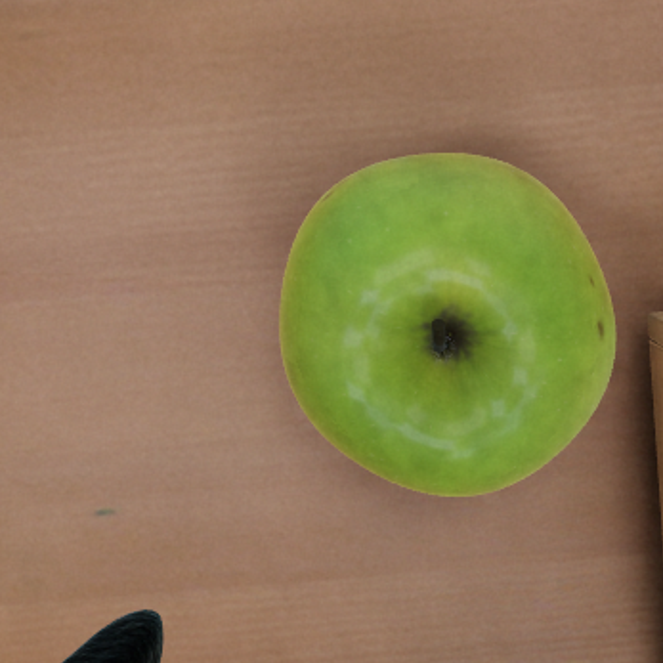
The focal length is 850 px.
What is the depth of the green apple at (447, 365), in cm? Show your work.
Actual size ≈ 7.2 cm
Opposite edges: (447, 152), (447, 496)
Apparent size = 496 − 152 = 344 px
Depth = focal length × actual size ÷ apparent size = 850 × 7.2 ÷ 344 = 17.8 cm
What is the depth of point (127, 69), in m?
0.228
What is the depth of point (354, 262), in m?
0.163
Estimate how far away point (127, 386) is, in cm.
24.2
